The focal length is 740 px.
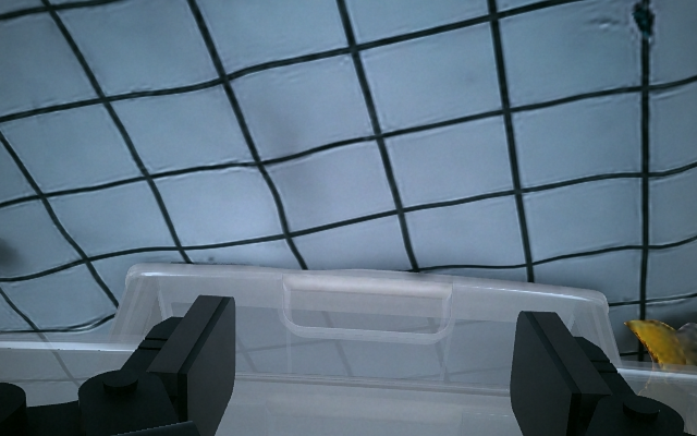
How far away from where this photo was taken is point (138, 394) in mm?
108

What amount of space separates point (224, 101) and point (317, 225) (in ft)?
0.223

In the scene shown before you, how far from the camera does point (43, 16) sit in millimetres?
250

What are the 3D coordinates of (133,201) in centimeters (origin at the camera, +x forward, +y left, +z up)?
(30.7, 8.9, 0.7)

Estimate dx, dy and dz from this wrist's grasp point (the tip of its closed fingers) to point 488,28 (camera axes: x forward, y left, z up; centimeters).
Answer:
(9.5, -4.2, 9.1)

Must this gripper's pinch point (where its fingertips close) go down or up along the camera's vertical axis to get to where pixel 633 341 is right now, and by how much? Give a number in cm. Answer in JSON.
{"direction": "down", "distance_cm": 3.2}

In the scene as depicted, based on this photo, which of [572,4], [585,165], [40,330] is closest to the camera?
[572,4]

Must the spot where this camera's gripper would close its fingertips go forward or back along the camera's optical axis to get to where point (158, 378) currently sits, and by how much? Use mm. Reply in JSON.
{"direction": "back", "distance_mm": 41}

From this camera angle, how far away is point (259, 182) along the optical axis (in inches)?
11.72

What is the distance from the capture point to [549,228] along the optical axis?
30.5 cm

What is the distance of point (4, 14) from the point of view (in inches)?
9.85

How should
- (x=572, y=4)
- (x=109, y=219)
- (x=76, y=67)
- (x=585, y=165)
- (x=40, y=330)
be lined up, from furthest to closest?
1. (x=40, y=330)
2. (x=109, y=219)
3. (x=585, y=165)
4. (x=76, y=67)
5. (x=572, y=4)

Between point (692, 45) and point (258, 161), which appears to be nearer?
point (692, 45)

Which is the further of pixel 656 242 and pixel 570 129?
pixel 656 242

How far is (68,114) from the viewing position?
0.916ft

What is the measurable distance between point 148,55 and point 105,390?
172 mm

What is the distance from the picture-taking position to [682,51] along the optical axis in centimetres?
25.0

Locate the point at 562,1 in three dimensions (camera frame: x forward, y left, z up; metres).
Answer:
(0.242, -0.070, 0.071)

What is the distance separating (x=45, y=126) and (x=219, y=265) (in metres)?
0.093

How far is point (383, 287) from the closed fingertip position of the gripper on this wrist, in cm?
17.4

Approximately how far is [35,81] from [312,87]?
0.101 meters

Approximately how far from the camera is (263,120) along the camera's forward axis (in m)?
0.274

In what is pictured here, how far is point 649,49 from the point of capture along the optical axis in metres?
0.251

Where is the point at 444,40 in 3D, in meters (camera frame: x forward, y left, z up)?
(0.252, -0.033, 0.060)

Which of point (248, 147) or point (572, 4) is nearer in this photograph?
point (572, 4)

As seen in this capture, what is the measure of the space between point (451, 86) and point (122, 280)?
178 mm

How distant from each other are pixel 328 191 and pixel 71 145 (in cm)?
10.2
